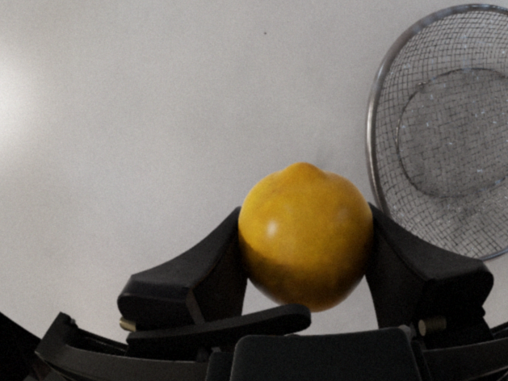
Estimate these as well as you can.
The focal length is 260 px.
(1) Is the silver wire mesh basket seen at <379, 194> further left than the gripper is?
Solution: no
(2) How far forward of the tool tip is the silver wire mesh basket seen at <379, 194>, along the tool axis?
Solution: 3 cm
